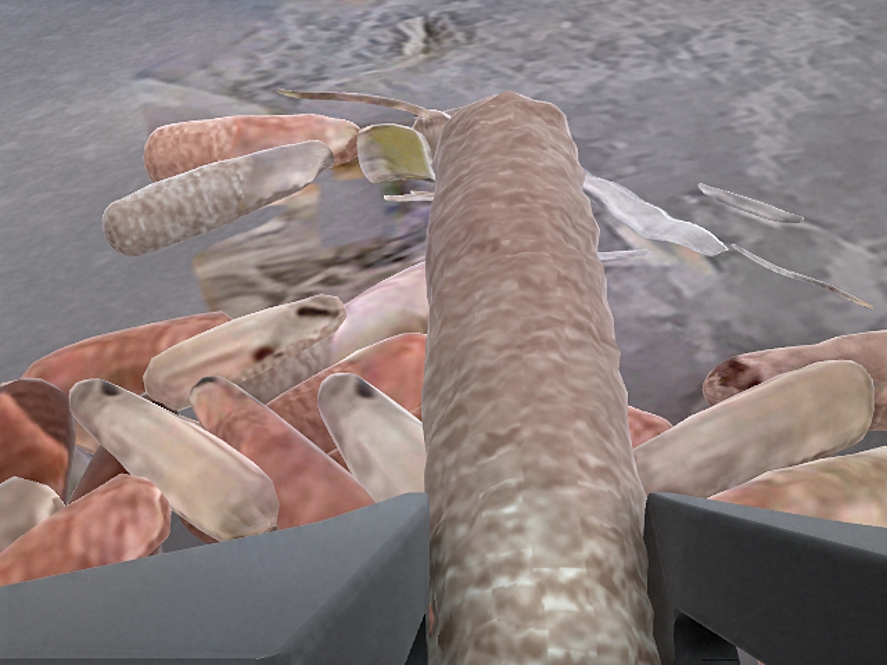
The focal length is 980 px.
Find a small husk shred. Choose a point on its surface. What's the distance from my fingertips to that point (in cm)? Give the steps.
Where the fingertips would meet: pixel (535, 550), depth ≈ 10.5 cm
Small husk shred: pixel (740, 200), depth ≈ 35.5 cm
Ahead = object depth − fingertip depth = 35.5 − 10.5 = 25.0 cm
Right of the fingertips ≈ 9.7 cm
Down from the fingertips ≈ -7.1 cm
Total distance = √(ahead² + right² + down²) = √(25.0² + 9.7² + (-7.1)²) = 27.7 cm
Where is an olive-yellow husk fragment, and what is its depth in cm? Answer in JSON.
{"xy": [394, 151], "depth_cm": 35.6}
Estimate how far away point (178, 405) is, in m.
0.27
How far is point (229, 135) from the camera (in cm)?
36.1
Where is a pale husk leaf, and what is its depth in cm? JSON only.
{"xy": [674, 232], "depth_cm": 33.7}
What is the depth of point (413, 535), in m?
0.07
